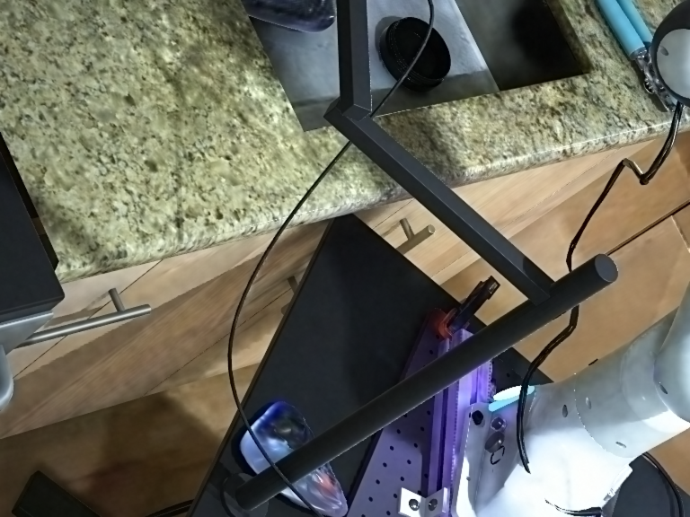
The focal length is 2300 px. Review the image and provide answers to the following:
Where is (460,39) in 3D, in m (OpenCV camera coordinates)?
(0.149, -0.283, 2.965)

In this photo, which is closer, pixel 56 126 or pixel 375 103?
pixel 56 126

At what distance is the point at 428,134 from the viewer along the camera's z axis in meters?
2.602

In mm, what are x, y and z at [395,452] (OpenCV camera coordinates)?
(55, 211, 2499)

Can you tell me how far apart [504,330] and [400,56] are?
849 millimetres

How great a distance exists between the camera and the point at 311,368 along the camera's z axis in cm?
249.7

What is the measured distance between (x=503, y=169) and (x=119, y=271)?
50.2 centimetres

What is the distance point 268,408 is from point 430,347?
0.268 metres

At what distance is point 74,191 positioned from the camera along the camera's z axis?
2.244 metres

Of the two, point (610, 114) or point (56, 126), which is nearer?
point (56, 126)

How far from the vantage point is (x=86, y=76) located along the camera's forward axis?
232.1cm

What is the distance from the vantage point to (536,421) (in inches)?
96.59

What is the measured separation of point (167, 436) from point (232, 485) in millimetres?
963

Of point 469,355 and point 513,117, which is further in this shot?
point 513,117

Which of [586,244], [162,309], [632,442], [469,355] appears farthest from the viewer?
[586,244]

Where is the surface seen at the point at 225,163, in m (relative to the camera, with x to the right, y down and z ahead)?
(-0.124, -0.098, 2.386)

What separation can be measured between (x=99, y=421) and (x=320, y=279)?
770 millimetres

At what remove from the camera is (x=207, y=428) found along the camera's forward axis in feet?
10.998

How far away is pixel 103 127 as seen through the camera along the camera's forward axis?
2.305 metres

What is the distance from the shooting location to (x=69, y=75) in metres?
2.307

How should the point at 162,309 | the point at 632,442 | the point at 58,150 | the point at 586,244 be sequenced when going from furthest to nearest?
the point at 586,244
the point at 162,309
the point at 632,442
the point at 58,150

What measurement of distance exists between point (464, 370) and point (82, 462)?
120.1 centimetres

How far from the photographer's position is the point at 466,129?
8.685ft
